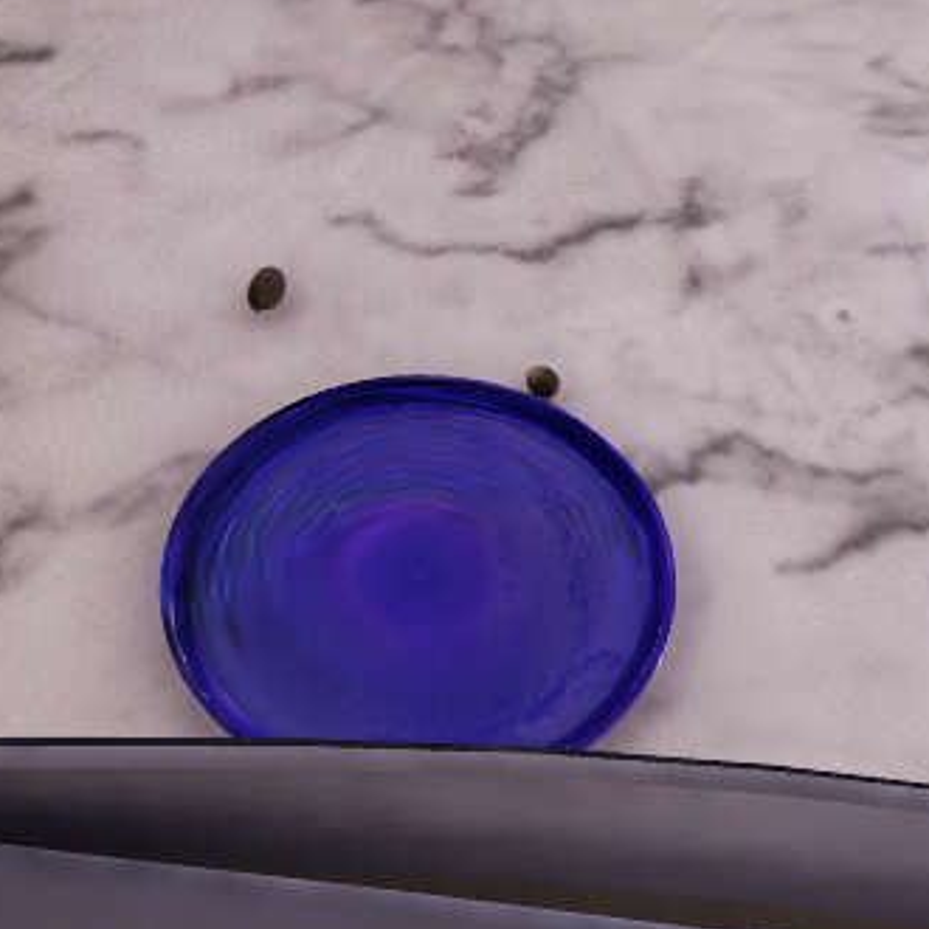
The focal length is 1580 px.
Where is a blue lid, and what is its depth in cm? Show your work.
Pixel: (406, 606)
Edge pixels: (163, 549), (675, 569)
Apparent size = sqrt((675 - 163)**2 + (569 - 549)**2) = 512 px
Actual size ~ 9.0 cm
Distance = focal length * actual size / apparent size = 1580 * 9.0 / 512 = 27.8 cm
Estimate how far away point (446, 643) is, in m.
0.268
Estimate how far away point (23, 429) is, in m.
0.294
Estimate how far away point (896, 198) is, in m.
0.332
